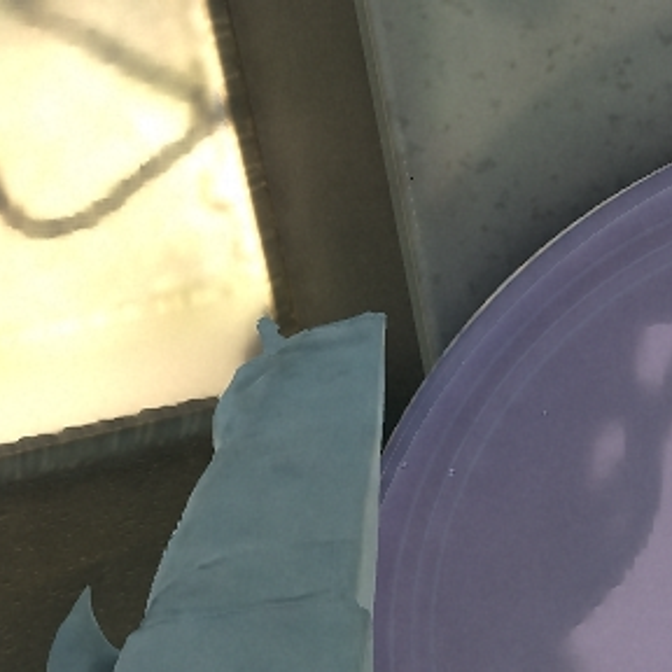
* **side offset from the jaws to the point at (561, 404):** 0.3 inches right
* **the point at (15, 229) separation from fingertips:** 12.3 inches
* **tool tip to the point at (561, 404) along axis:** 2.9 inches
